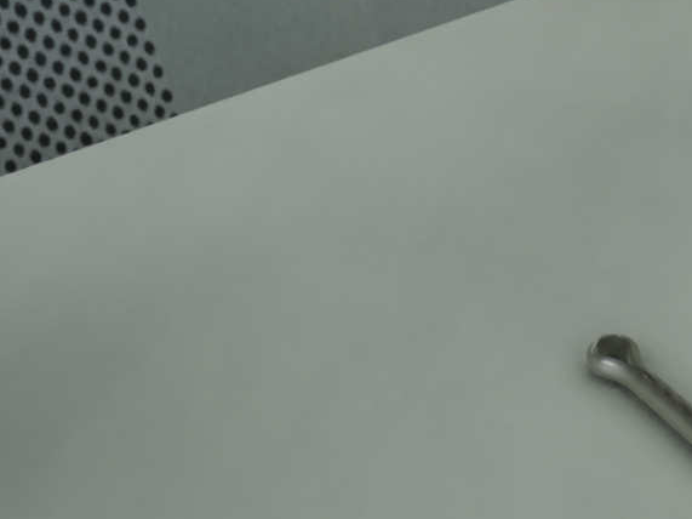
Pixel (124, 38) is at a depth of 11.9 inches.
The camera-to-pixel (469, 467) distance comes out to 6.6 inches.
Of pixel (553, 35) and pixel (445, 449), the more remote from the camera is pixel (553, 35).
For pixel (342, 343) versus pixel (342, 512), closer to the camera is pixel (342, 512).
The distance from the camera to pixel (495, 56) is 10.4 inches.
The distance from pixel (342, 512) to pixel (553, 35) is 5.6 inches.
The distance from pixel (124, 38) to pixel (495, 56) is 3.8 inches.
